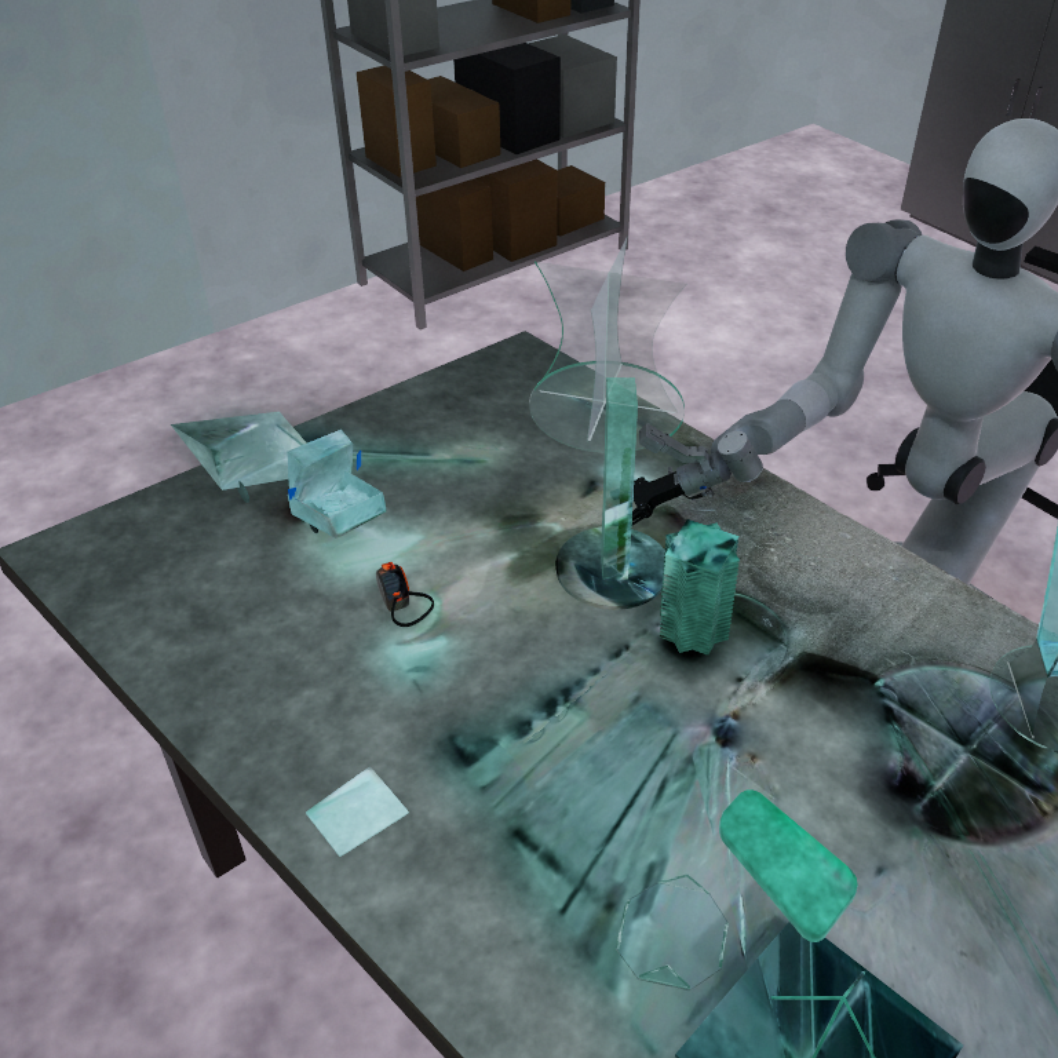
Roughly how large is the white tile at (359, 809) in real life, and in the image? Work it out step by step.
Real size ≈ 11.2 cm
Opposite edges: (323, 836), (389, 789)
Size in pixels = √((389 − 323)² + (836 − 789)²) = 81 px
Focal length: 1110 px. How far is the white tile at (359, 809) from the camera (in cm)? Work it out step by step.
Distance from the camera = focal length × real size ÷ size in pixels = 1110 × 11.2 ÷ 81 = 153.5 cm
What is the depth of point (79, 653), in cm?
186.1
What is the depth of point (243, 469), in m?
2.066
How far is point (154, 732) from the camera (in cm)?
172.5
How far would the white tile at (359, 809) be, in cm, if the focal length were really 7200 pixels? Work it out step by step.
Distance from the camera = focal length × real size ÷ size in pixels = 7200 × 11.2 ÷ 81 = 995.6 cm
